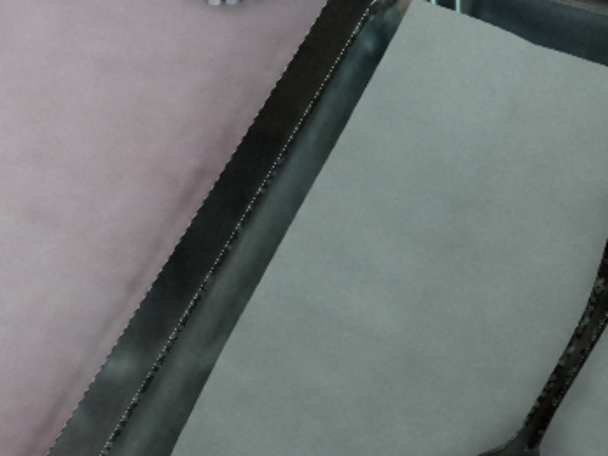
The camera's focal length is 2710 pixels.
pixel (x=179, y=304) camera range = 67.0 centimetres
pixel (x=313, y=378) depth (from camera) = 66.4 centimetres
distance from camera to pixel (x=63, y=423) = 66.7 centimetres
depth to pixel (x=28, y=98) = 75.0 centimetres
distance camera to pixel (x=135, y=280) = 70.1 centimetres
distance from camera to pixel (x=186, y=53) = 76.3 centimetres
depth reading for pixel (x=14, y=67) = 76.0 centimetres
